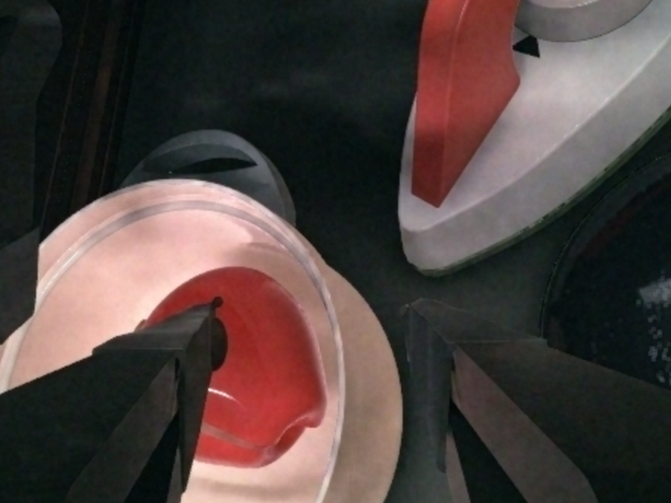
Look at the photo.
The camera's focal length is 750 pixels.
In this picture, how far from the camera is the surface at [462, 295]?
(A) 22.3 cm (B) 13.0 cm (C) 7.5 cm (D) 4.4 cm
A
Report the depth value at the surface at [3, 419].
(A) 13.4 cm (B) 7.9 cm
B
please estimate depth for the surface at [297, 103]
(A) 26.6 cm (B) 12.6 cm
A
